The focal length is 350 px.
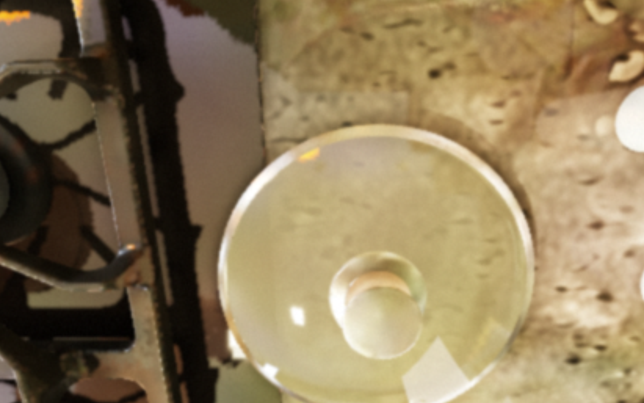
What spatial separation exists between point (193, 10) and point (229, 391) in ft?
0.795

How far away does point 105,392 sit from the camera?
25.8 cm

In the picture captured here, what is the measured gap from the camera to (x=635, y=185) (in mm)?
195

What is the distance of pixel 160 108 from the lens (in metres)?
0.213

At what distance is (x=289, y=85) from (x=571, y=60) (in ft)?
0.520

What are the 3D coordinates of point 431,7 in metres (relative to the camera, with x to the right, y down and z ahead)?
(0.062, -0.104, 0.191)

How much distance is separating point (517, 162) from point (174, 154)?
0.670 feet

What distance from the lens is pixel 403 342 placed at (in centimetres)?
16.8

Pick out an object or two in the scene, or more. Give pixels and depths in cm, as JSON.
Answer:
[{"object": "grate", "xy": [41, 367], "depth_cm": 20.3}, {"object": "glass lid", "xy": [342, 217], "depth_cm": 19.0}]

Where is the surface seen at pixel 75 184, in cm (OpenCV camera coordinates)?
(-14.7, -0.9, 22.8)

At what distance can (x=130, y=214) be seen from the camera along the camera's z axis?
197mm

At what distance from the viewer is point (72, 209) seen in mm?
231

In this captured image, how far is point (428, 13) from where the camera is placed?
0.631 ft

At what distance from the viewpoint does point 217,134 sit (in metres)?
0.213
